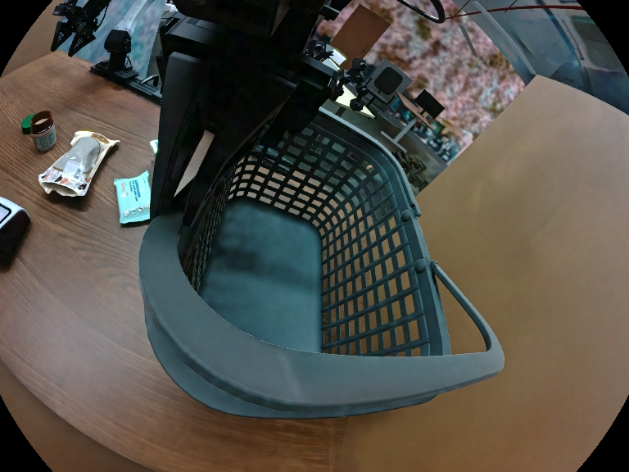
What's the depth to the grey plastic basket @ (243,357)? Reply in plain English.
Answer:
Relative to the camera, the grey plastic basket @ (243,357) sits at a depth of 6.5 centimeters.
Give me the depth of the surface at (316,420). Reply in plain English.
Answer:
Along the camera's viewing axis, the surface at (316,420) is 35.7 centimeters out.
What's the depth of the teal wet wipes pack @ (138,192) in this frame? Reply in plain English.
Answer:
From the viewpoint of this photo, the teal wet wipes pack @ (138,192) is 38.5 centimeters away.
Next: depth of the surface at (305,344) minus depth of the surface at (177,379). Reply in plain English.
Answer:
Relative to the surface at (177,379), the surface at (305,344) is further back by 31.1 centimeters.
